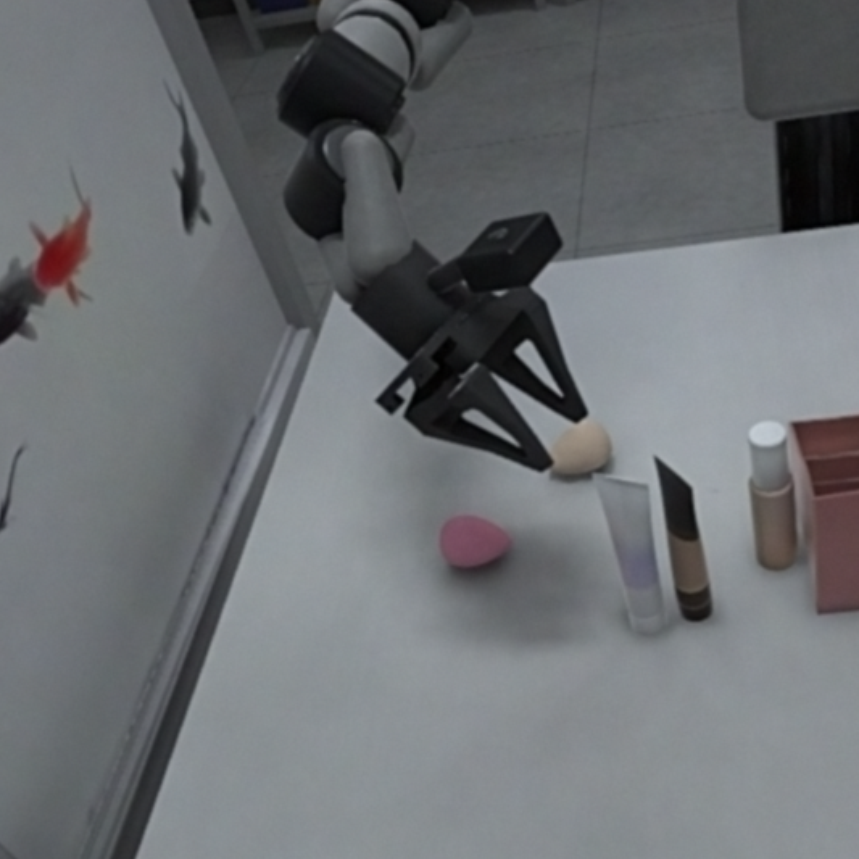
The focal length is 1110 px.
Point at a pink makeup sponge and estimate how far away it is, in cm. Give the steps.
Position in the image: (477, 534)
Edge pixels: (438, 541), (512, 541)
Size in the image = 512 - 438 = 74 px
True size ≈ 5.6 cm
Distance from the camera = focal length · true size / size in the image = 1110 · 5.6 / 74 = 84.0 cm
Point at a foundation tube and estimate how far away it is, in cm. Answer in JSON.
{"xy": [682, 514], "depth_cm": 69.3}
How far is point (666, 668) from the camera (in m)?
0.748
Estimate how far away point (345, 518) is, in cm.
91.6
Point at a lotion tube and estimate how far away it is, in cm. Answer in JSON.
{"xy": [635, 576], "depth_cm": 72.7}
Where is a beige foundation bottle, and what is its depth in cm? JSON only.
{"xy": [782, 503], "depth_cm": 74.4}
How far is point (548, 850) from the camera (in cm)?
66.8
